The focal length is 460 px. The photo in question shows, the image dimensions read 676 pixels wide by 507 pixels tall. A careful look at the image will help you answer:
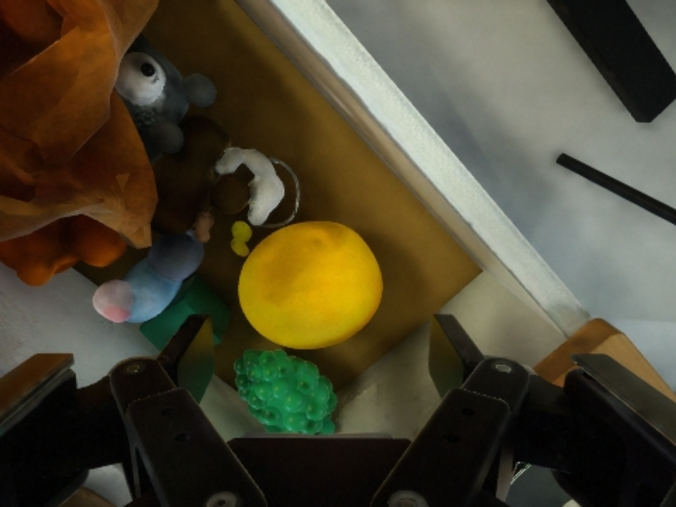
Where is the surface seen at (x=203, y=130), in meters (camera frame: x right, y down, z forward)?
(-0.055, -0.050, 0.186)

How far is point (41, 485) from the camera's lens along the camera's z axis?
10.2cm

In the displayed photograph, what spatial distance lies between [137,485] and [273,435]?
0.029 m

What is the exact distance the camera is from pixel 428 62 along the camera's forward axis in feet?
2.243

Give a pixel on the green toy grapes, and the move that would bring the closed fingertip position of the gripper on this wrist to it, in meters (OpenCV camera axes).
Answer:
[275, 404], offset (-0.025, 0.050, 0.065)

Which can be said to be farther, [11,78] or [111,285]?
[111,285]

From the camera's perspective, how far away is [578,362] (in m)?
0.110

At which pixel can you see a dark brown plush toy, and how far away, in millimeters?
[180,206], 191 millimeters

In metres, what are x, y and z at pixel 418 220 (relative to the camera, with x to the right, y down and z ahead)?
(0.042, -0.017, 0.245)

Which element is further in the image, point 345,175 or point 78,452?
point 345,175

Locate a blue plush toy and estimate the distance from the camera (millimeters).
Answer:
[128,295], 196 millimeters

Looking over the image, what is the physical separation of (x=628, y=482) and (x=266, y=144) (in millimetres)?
188

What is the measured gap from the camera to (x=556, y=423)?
0.350 ft

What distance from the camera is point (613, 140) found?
760mm

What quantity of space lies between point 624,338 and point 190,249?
175mm

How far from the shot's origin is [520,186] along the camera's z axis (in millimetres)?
765

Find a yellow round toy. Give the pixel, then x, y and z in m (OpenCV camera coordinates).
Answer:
[323,289], at (-0.006, 0.015, 0.189)

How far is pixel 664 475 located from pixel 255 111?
0.646ft

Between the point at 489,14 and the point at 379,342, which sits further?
the point at 489,14

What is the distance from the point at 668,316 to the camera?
0.886 metres

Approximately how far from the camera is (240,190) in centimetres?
19.3
